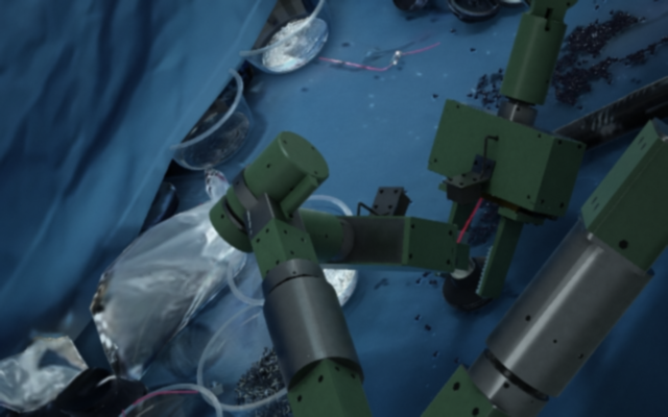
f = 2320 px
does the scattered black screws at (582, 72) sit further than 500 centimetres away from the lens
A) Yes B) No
B

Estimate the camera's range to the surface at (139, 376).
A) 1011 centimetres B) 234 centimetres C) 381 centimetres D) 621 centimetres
B

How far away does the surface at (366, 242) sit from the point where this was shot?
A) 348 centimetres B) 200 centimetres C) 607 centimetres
B

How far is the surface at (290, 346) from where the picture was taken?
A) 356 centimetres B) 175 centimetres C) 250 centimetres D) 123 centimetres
B

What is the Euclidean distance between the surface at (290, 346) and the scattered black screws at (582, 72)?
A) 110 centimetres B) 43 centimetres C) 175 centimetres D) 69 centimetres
D

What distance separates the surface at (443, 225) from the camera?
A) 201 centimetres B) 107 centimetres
A

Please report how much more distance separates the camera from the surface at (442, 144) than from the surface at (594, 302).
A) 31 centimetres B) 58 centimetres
B

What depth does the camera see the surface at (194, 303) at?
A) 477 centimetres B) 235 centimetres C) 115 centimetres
B

